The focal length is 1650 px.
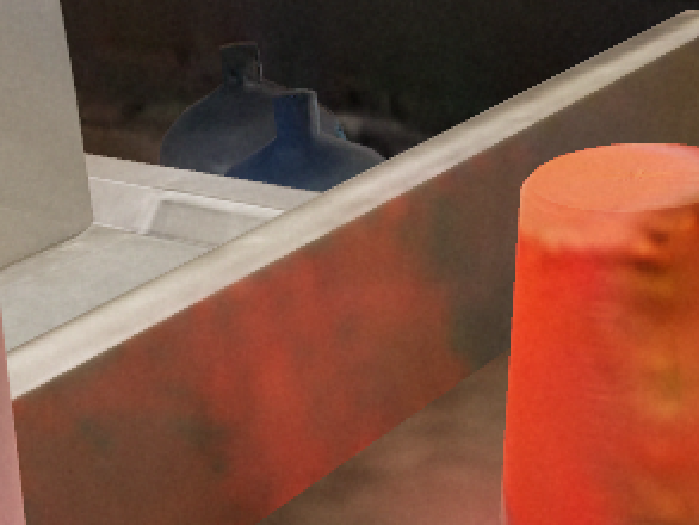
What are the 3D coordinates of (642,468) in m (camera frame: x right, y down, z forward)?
(0.062, 0.043, 0.359)

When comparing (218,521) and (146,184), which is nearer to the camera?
(218,521)

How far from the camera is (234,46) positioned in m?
2.264

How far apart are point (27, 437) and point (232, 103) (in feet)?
6.274

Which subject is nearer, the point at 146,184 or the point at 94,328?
the point at 94,328

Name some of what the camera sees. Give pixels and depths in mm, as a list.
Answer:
- orange cup [664, 452]: 357 mm

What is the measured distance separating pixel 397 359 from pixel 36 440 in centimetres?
12.7

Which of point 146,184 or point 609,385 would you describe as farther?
point 146,184

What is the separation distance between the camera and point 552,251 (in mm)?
357

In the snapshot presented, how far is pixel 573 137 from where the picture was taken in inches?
19.79

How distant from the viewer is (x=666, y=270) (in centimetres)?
34.7

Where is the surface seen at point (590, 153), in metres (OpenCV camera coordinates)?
(0.055, -0.025, 0.384)

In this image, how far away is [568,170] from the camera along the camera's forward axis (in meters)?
0.375

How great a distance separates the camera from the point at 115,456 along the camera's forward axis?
369 mm

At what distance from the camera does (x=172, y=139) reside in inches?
88.98

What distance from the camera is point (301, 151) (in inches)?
77.88

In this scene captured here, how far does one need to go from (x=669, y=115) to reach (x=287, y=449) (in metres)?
0.202

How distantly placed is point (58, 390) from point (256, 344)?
0.209ft
